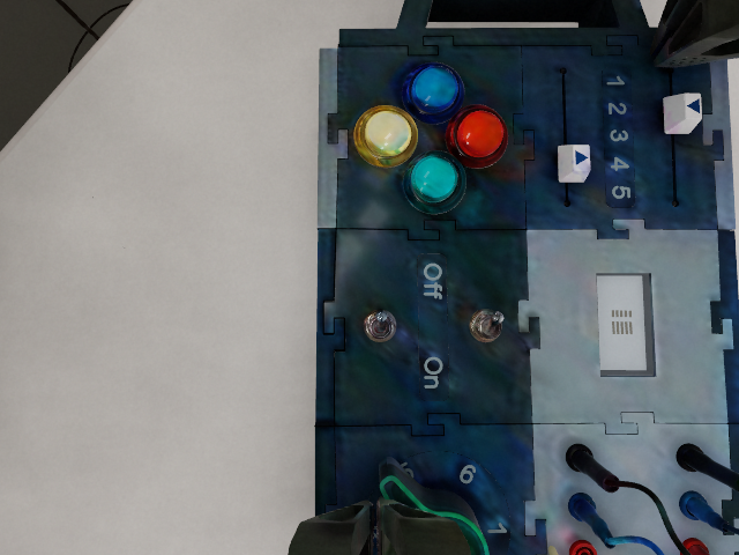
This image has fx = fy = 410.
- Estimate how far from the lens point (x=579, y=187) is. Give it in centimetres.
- 21.6 cm.
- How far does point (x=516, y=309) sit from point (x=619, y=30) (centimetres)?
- 16.3 cm.
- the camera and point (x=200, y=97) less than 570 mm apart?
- Yes.
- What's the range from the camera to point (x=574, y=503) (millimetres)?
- 215 mm.
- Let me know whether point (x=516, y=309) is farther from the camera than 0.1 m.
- Yes.
